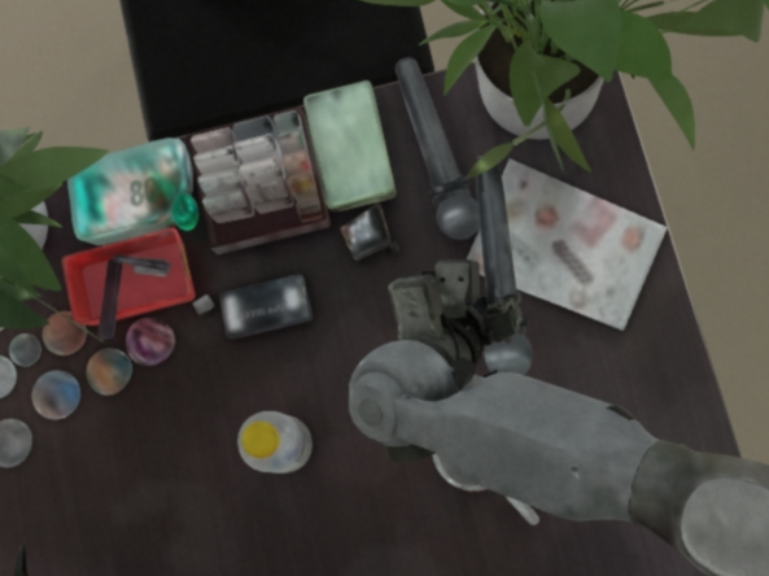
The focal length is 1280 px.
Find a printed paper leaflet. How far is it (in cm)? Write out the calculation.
Pixel: (595, 260)
Edge pixels: (543, 299), (588, 193)
Apparent size = sqrt((588 - 543)^2 + (299 - 193)^2) = 115 px
Actual size ≈ 14.2 cm
Depth = focal length * actual size / apparent size = 1280 * 14.2 / 115 = 158.1 cm
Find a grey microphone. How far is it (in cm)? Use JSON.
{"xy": [499, 248], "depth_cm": 144.0}
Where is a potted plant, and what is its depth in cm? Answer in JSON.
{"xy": [541, 34], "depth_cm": 144.5}
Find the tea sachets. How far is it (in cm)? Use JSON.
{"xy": [276, 190], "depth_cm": 152.2}
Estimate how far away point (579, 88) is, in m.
1.435
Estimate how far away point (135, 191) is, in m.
1.553
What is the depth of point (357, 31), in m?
1.926
